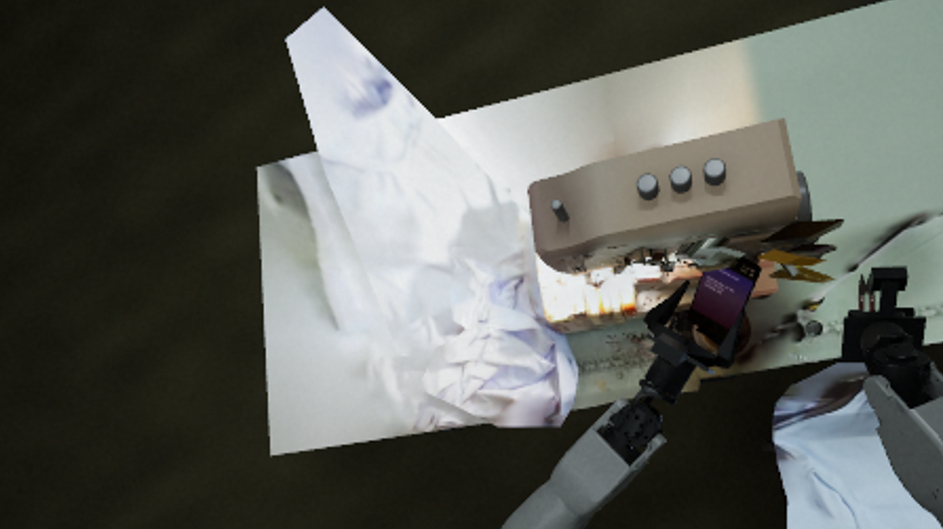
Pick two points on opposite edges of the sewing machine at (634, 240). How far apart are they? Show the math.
Real size ≈ 41.9 cm
Edges: (536, 264), (809, 199)
Size in pixels = √((809 - 536)² + (264 - 199)²) = 281 px
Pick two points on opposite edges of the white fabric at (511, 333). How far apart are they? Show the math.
Real size ≈ 30.5 cm
Edges: (490, 423), (531, 248)
Size in pixels = √((531 - 490)² + (423 - 248)²) = 180 px
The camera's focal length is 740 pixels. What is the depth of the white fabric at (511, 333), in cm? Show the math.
Distance = focal length · real size / size in pixels = 740 · 30.5 / 180 = 125.4 cm
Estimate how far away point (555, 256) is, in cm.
95.2
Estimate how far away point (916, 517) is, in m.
1.188
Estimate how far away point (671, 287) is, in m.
1.169
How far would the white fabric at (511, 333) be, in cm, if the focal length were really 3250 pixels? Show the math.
Distance = focal length · real size / size in pixels = 3250 · 30.5 / 180 = 550.7 cm
